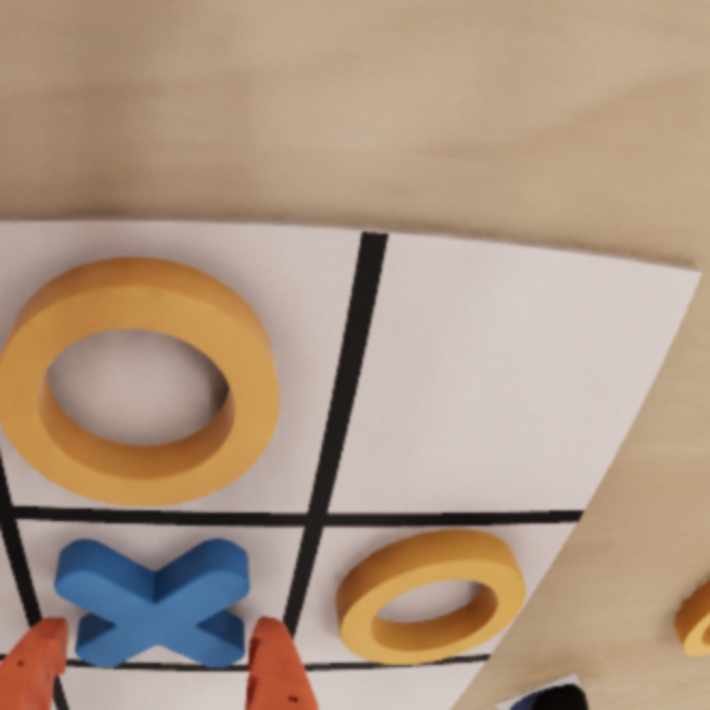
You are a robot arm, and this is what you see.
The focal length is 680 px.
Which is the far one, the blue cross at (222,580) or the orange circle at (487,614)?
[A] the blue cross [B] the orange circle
[B]
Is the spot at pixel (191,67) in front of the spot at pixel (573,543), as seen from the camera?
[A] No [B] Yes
[B]
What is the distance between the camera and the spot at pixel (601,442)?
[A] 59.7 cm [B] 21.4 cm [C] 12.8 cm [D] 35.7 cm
[C]
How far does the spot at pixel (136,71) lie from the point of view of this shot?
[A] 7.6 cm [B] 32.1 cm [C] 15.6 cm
[A]
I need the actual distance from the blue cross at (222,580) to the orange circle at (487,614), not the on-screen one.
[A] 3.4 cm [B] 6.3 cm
[B]
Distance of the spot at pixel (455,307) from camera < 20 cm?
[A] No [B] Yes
[B]
